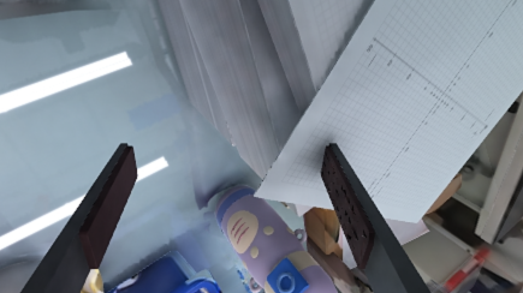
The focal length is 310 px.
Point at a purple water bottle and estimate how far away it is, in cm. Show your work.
Location: (263, 237)
Edge pixels: (240, 258), (301, 228)
Apparent size = √((301 - 240)² + (258 - 228)²) = 68 px
Real size ≈ 8.1 cm
Distance = focal length × real size / apparent size = 310 × 8.1 / 68 = 36.9 cm
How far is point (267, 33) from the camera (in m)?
0.138
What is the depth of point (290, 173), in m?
0.152
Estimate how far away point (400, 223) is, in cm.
63.3
